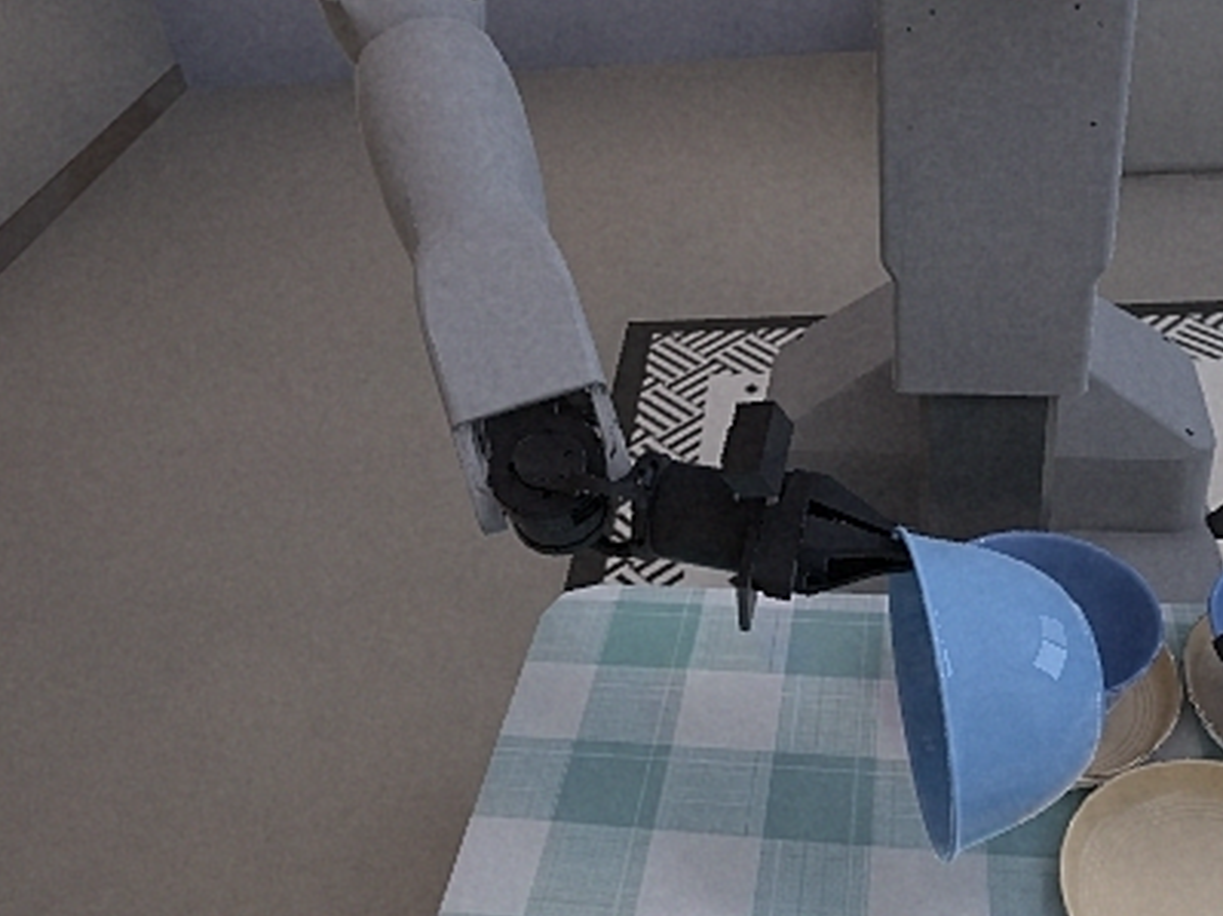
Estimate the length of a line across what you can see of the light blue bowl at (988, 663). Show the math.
True size ≈ 13.5 cm
Opposite edges: (977, 545), (1023, 823)
Size in pixels = √((1023 - 977)² + (823 - 545)²) = 282 px
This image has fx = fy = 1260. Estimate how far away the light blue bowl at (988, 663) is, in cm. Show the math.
Depth = focal length × true size / size in pixels = 1260 × 13.5 / 282 = 60.3 cm
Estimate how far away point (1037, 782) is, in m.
0.59
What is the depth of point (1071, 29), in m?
0.90
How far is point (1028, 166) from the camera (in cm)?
96.6
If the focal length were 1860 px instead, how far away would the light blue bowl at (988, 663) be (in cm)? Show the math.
Depth = focal length × true size / size in pixels = 1860 × 13.5 / 282 = 89.0 cm
